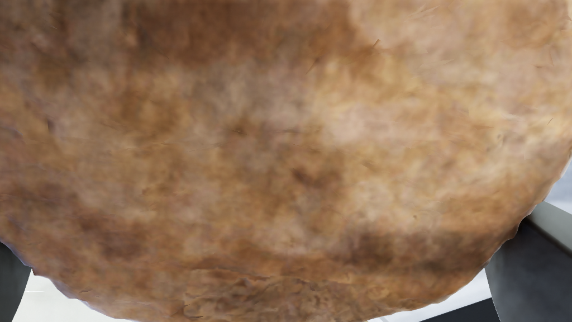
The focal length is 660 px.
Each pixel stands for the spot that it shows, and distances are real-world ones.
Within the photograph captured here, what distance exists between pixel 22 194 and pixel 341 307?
2.04 inches

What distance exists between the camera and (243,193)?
0.302 ft

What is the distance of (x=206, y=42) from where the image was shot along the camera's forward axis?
0.078 metres

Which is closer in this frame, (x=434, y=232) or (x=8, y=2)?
(x=8, y=2)

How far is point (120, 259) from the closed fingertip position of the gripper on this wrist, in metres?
0.028

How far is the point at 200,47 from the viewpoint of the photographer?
7.9 cm

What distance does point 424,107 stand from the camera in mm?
84

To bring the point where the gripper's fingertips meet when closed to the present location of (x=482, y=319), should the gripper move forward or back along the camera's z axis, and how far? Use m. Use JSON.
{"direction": "forward", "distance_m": 0.543}

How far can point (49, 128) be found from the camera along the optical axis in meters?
0.087

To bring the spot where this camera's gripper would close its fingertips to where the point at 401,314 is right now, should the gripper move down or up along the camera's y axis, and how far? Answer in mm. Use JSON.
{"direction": "down", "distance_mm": 153}

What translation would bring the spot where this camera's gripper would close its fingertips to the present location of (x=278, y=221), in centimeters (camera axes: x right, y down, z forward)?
(0.4, 0.0, -2.4)

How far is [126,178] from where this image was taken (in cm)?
9.1

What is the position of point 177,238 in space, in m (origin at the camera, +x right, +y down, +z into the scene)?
(-0.016, 0.011, 0.098)

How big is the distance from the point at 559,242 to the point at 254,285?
45 mm

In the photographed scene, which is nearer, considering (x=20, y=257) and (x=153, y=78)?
(x=153, y=78)

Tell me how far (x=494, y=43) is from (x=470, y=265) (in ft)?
0.124

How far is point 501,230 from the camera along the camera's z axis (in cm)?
9.7

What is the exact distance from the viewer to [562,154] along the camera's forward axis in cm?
8.8

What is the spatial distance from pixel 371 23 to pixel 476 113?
0.062 feet

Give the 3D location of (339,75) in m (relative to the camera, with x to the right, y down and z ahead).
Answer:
(0.007, -0.011, 0.081)

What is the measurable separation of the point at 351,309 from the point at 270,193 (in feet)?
0.094

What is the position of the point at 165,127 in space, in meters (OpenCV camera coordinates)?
(-0.016, -0.004, 0.086)

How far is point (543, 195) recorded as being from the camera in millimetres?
93
